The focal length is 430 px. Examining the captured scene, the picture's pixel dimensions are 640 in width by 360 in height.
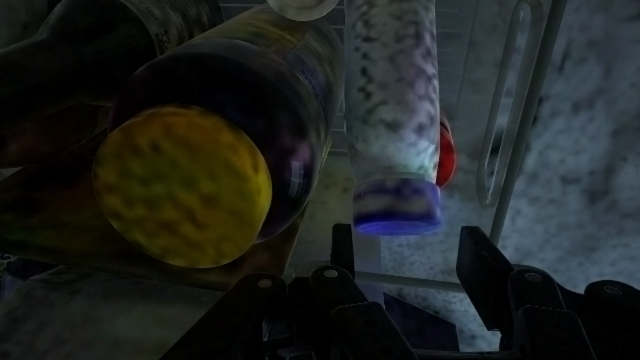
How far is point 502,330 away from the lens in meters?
0.13

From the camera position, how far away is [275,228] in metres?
0.16

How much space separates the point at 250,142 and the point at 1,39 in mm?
133

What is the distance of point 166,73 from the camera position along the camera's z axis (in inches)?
5.40

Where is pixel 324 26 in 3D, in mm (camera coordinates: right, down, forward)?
(2, -85, 237)

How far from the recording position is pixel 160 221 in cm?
13.8

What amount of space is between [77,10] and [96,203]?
0.267 feet

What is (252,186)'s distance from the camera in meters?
0.13

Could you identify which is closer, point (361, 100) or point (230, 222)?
point (230, 222)

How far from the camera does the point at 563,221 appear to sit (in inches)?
11.84

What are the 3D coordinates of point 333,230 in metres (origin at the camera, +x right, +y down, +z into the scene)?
(0.005, 0.019, 0.157)

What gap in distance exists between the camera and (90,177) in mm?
210

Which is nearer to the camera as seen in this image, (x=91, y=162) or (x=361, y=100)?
(x=361, y=100)

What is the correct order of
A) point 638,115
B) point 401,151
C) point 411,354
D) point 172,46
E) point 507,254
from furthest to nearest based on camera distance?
point 507,254, point 638,115, point 172,46, point 401,151, point 411,354

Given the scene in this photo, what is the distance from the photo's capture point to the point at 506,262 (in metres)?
0.13

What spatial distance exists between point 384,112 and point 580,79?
162 mm

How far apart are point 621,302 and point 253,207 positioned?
10.2cm
